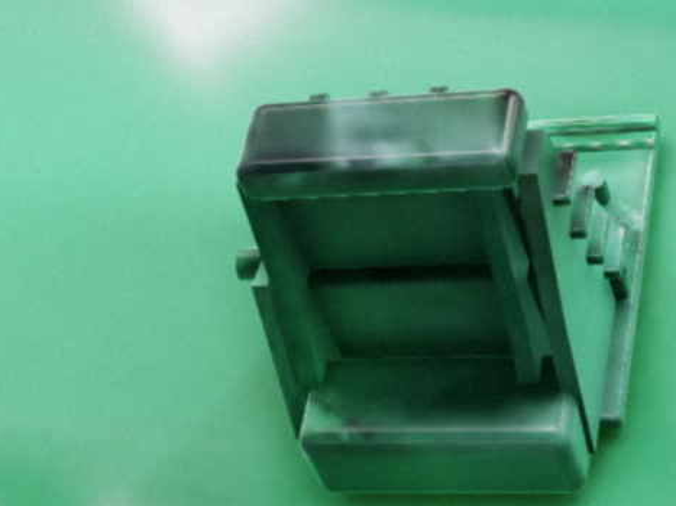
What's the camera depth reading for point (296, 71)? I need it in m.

0.404 meters

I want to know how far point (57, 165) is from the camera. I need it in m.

0.407 meters

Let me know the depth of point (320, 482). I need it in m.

0.338 meters

